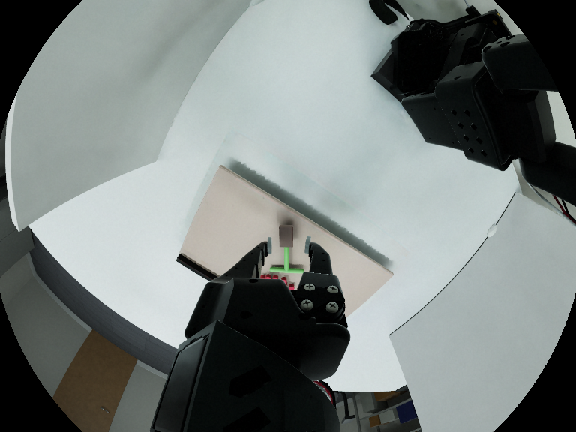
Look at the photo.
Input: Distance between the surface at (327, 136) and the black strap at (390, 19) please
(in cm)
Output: approx 13.6 cm
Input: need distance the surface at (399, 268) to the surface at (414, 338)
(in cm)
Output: roughly 14.4 cm
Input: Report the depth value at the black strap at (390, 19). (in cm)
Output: About 10.6 cm.
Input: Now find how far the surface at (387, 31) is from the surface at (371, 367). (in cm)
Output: ~57.3 cm
